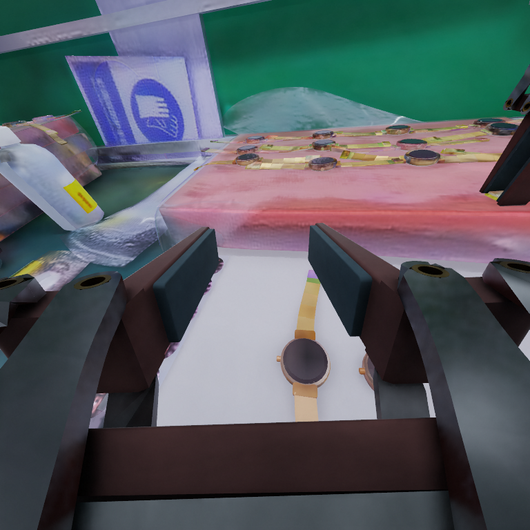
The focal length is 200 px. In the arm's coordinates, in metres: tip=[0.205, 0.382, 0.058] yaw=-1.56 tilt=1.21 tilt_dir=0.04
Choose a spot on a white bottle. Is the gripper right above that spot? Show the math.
White bottle: pixel (27, 174)
Spot straight below the gripper: (275, 334)
Error right in the image ≈ -0.339 m
Error up in the image ≈ 0.219 m
Image right, in the arm's axes = (cos(yaw), sin(yaw)) = (cos(-1.56), sin(-1.56)) = (0.011, -1.000)
Image up, in the arm's axes = (-sin(yaw), cos(yaw)) = (1.000, 0.011)
Move = error right × image right + error up × image up = -0.339 × (0.011, -1.000) + 0.219 × (1.000, 0.011) = (0.215, 0.341) m
New position = tip + move = (0.205, 0.382) + (0.215, 0.341) = (0.420, 0.723) m
Length of the move = √(0.215² + 0.341²) = 0.403 m
Lined up (within 0.02 m)? 0.403 ≥ 0.02, so no
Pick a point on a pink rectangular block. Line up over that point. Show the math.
Pink rectangular block: pixel (374, 179)
Spot straight below the gripper: (275, 334)
Error right in the image ≈ 0.135 m
Error up in the image ≈ 0.158 m
Image right, in the arm's axes = (cos(yaw), sin(yaw)) = (cos(-1.56), sin(-1.56)) = (0.011, -1.000)
Image up, in the arm's axes = (-sin(yaw), cos(yaw)) = (1.000, 0.011)
Move = error right × image right + error up × image up = 0.135 × (0.011, -1.000) + 0.158 × (1.000, 0.011) = (0.159, -0.133) m
New position = tip + move = (0.205, 0.382) + (0.159, -0.133) = (0.364, 0.249) m
Length of the move = √(0.159² + (-0.133)²) = 0.207 m
Lined up already (within 0.02 m)? 0.207 ≥ 0.02, so no
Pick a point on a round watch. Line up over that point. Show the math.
Round watch: pixel (434, 156)
Spot straight below the gripper: (275, 334)
Error right in the image ≈ 0.215 m
Error up in the image ≈ 0.182 m
Image right, in the arm's axes = (cos(yaw), sin(yaw)) = (cos(-1.56), sin(-1.56)) = (0.011, -1.000)
Image up, in the arm's axes = (-sin(yaw), cos(yaw)) = (1.000, 0.011)
Move = error right × image right + error up × image up = 0.215 × (0.011, -1.000) + 0.182 × (1.000, 0.011) = (0.184, -0.213) m
New position = tip + move = (0.205, 0.382) + (0.184, -0.213) = (0.389, 0.169) m
Length of the move = √(0.184² + (-0.213)²) = 0.281 m
Lined up already (within 0.02 m)? 0.281 ≥ 0.02, so no
